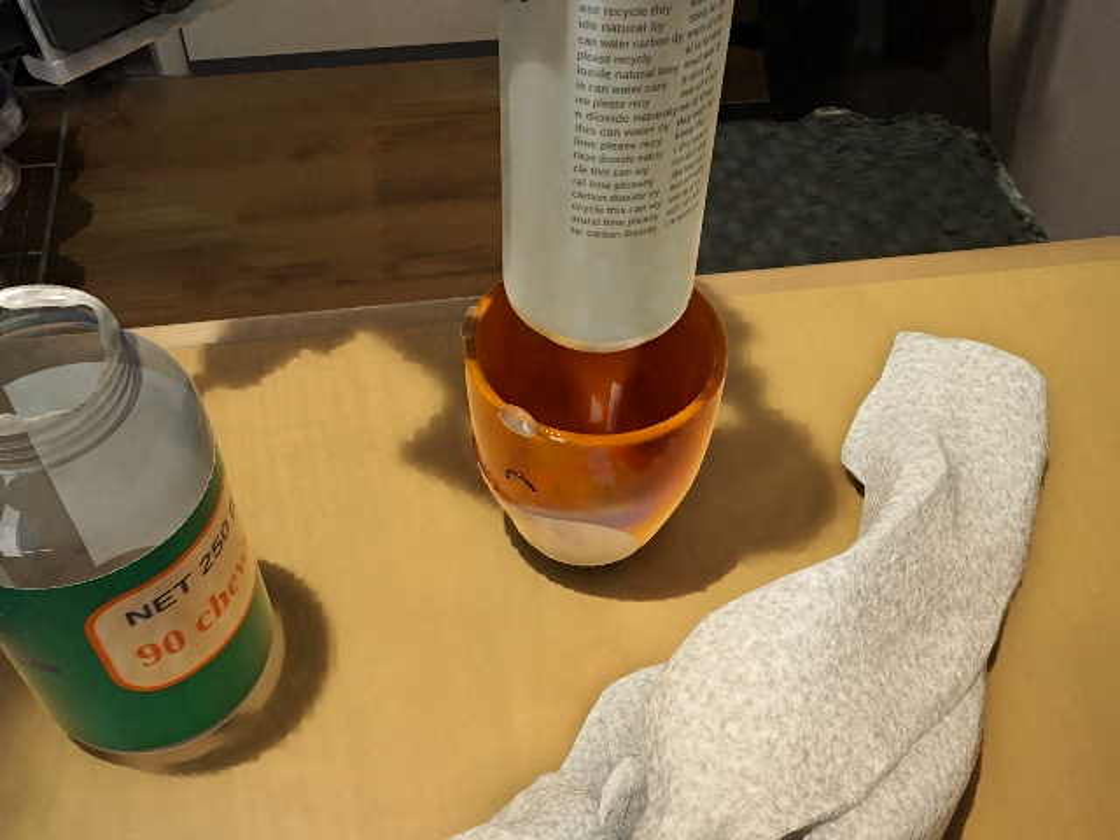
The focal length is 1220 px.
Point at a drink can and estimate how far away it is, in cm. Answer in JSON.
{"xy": [639, 104], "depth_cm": 29.3}
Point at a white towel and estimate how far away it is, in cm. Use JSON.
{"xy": [956, 475], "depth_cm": 44.9}
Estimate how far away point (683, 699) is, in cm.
35.8
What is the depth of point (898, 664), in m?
0.390
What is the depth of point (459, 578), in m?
0.448
